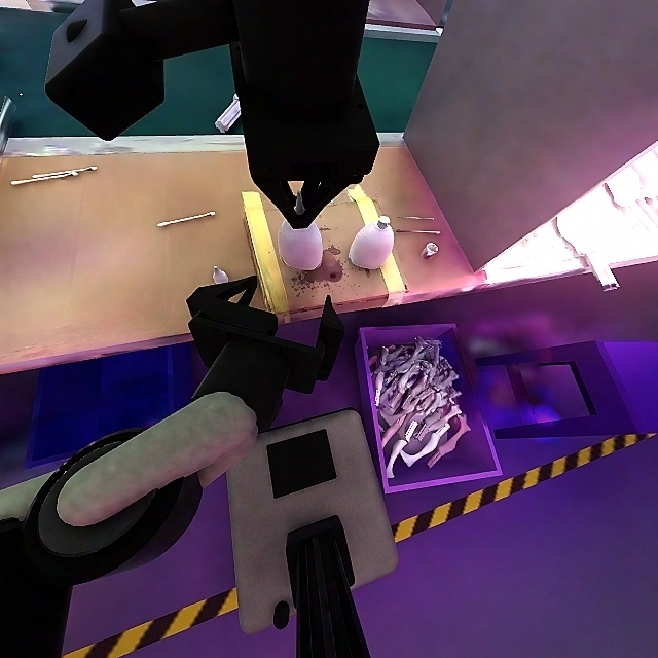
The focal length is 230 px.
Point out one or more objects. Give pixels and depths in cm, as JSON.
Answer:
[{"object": "white plastic bottle", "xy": [299, 251], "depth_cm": 23.3}, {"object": "doll leg", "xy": [226, 122], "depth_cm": 37.4}]

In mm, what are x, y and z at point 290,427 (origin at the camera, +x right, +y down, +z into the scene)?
(-133, 339, 781)

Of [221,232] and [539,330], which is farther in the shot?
[539,330]

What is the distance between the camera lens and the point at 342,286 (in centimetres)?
28.8

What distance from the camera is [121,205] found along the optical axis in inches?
11.85

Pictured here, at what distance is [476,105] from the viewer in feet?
0.94

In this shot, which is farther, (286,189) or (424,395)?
(424,395)

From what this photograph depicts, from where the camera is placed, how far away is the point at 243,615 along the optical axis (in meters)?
0.59

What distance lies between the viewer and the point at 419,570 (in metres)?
0.83

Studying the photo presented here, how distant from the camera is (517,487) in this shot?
3.172 feet

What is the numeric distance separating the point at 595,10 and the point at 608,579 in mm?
1679

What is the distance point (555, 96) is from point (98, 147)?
0.57 metres

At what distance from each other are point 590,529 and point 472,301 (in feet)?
3.57

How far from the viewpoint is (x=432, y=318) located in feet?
4.00

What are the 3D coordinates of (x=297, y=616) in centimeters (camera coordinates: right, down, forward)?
(-5.4, 49.7, 39.1)

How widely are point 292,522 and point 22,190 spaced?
0.89 metres

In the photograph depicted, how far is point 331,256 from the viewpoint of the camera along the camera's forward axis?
0.30m

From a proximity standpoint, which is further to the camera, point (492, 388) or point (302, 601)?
point (492, 388)
